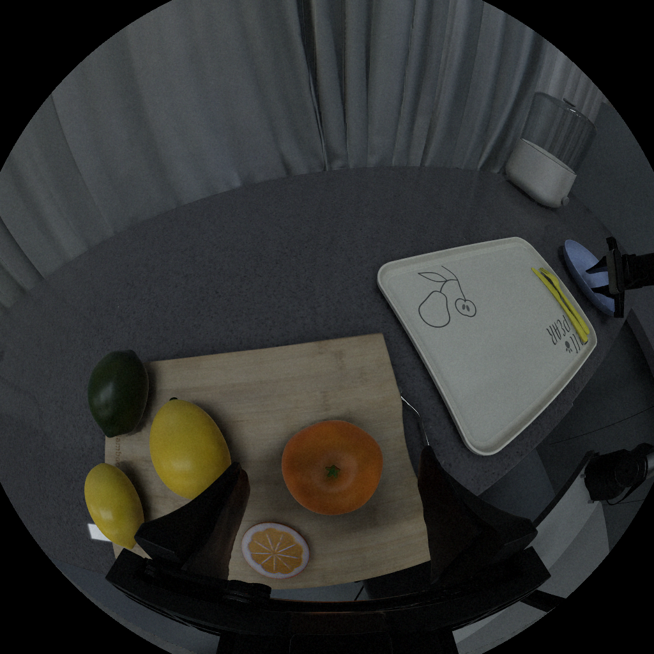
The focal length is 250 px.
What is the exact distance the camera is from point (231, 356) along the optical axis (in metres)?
0.236

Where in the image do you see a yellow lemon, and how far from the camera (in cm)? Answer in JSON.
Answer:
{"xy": [174, 453], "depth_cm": 13.0}

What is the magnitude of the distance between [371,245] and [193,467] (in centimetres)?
33.9

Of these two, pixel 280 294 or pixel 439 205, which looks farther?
pixel 439 205

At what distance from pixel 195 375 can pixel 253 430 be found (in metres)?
0.083

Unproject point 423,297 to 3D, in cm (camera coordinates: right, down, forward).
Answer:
(12.1, -3.6, 29.4)

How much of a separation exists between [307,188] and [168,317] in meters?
0.346

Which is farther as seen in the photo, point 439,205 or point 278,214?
point 439,205

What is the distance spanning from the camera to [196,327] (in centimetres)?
27.1

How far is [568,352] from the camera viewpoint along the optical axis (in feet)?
0.830

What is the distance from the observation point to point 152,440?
13.7 centimetres

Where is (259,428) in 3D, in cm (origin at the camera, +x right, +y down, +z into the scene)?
(-5.9, 8.9, 20.1)

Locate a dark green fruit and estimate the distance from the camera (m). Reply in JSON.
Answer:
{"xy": [124, 402], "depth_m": 0.161}

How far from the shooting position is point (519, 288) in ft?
1.022

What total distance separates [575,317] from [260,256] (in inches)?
21.26

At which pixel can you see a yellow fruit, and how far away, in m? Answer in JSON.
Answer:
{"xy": [123, 517], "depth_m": 0.111}

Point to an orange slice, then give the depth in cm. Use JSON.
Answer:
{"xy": [264, 548], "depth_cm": 14.2}

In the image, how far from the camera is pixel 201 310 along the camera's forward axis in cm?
28.4

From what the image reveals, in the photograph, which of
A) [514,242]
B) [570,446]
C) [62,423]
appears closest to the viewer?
[62,423]

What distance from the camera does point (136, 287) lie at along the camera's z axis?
1.003 feet

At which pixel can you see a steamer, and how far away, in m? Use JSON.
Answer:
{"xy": [525, 175], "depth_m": 0.474}

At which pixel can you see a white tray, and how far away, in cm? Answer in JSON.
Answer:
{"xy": [490, 322], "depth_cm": 27.7}

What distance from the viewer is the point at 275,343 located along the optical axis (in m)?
0.263
